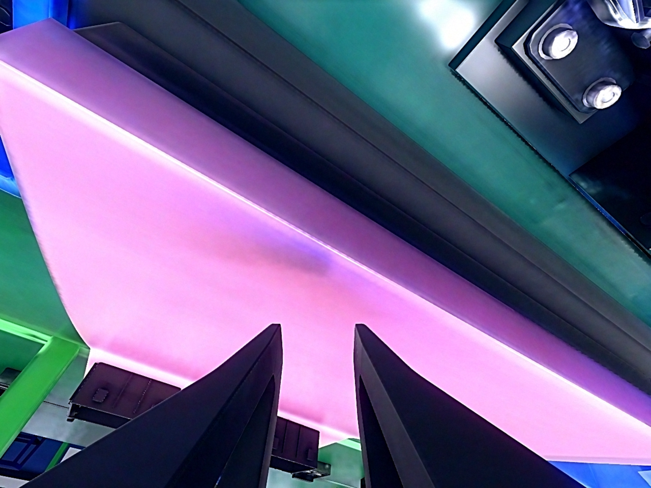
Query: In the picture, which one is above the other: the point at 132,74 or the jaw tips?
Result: The point at 132,74.
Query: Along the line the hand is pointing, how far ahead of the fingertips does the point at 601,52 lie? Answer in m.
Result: 0.076 m.
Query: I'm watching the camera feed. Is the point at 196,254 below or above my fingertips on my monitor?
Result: Above.
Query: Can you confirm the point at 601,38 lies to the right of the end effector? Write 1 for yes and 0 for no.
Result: 1
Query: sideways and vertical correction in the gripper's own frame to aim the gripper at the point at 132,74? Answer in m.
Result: 0.060 m left; 0.077 m up.
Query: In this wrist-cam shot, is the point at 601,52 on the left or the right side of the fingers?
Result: Right.
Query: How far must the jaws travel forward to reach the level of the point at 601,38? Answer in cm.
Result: 7.5 cm.
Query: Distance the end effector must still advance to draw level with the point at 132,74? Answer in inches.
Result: 1.3 in.
